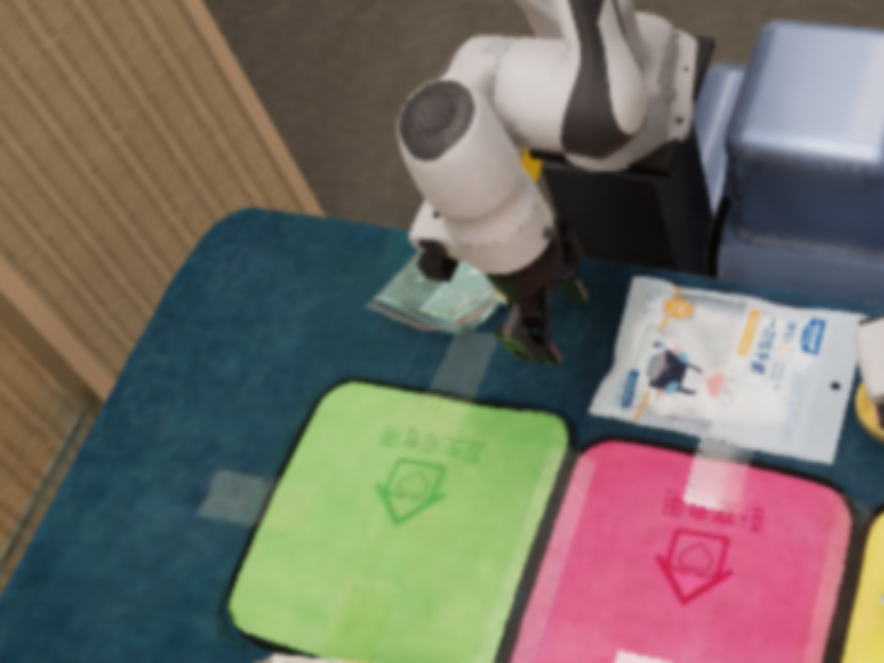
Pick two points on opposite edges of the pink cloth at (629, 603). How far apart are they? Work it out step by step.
Physical size ≈ 28.5 cm
Edges: (509, 562), (793, 660)
Apparent size = √((793 − 509)² + (660 − 562)²) = 300 px
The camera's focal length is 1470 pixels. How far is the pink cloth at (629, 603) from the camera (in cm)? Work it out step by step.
Distance from the camera = focal length × physical size ÷ apparent size = 1470 × 28.5 ÷ 300 = 139.7 cm
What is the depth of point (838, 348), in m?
1.497
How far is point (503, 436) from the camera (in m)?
1.505
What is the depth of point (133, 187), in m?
2.033
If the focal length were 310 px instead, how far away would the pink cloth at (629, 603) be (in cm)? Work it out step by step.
Distance from the camera = focal length × physical size ÷ apparent size = 310 × 28.5 ÷ 300 = 29.4 cm
